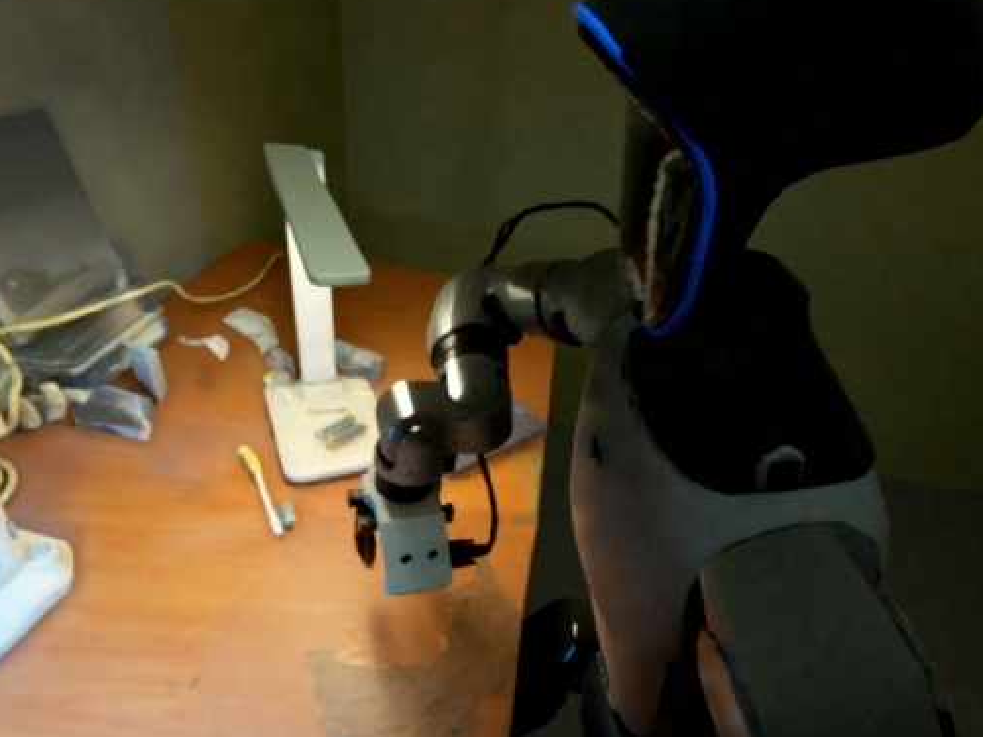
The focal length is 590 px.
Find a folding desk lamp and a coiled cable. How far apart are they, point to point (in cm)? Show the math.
Folding desk lamp: at (307, 456), depth ≈ 66.4 cm
Coiled cable: at (73, 315), depth ≈ 66.9 cm
Offset in the image plane ≈ 31.4 cm
Depth offset = 66.9 - 66.4 = 0.5 cm
Distance = √(offset in the image plane² + depth offset²) = √(31.4² + 0.5²) = 31.4 cm
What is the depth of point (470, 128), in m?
1.540
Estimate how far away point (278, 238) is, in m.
1.272
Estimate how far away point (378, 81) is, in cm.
148.1
